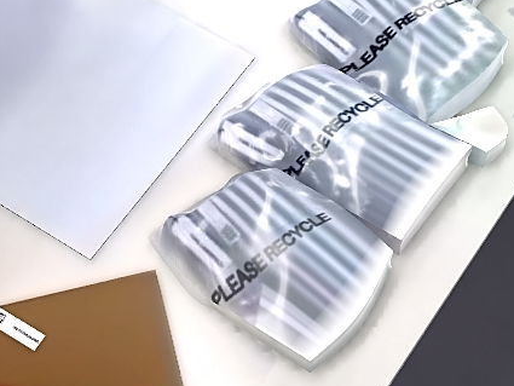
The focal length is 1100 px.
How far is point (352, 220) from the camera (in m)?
1.736
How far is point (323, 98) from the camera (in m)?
1.812
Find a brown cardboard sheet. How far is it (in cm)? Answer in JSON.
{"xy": [127, 335], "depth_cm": 171.9}
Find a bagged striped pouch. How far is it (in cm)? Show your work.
Location: (350, 121)
Edge pixels: (266, 83), (452, 185)
Span in pixels = √((452 − 266)² + (185 − 83)²) = 212 px
True span ≈ 35.1 cm
Depth = focal length × true span / span in pixels = 1100 × 35.1 / 212 = 182.1 cm
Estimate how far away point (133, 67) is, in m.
1.944
